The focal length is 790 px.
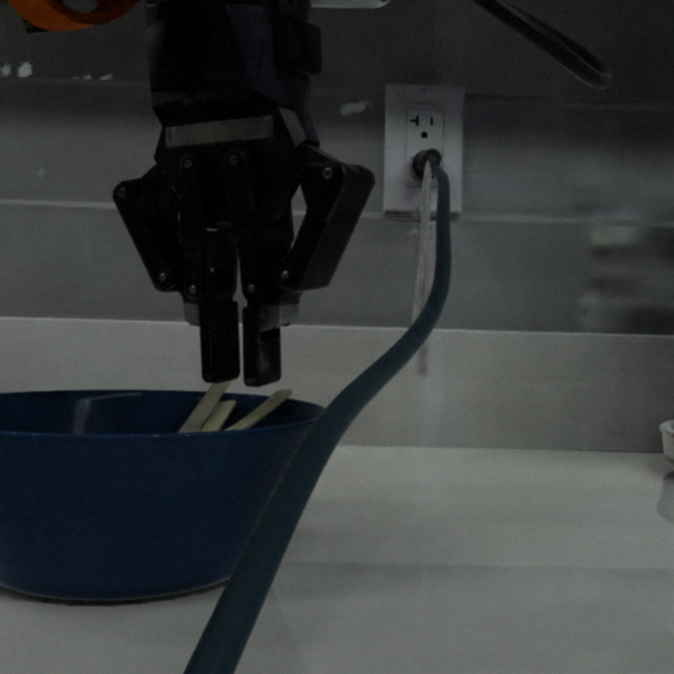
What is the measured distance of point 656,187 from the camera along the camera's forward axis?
709 mm

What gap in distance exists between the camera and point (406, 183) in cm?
69.2

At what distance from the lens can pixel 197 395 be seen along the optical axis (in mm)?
429

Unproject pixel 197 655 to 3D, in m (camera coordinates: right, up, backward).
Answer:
(-0.025, -0.057, -0.142)

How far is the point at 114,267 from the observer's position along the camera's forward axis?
0.693 metres

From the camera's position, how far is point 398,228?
701 mm

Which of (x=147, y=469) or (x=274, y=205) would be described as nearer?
(x=147, y=469)

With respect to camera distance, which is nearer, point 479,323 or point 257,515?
point 257,515

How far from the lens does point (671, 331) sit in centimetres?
71.1

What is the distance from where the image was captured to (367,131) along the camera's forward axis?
69.9cm

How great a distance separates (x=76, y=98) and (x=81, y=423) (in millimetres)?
389

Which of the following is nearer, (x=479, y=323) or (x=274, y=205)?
(x=274, y=205)

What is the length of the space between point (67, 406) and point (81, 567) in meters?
0.146

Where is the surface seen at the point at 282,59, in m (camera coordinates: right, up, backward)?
(-0.023, 0.116, -0.328)

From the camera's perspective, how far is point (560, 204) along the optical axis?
27.80 inches

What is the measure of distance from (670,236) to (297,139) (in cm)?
49.1

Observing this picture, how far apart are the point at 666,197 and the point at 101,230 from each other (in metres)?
0.505
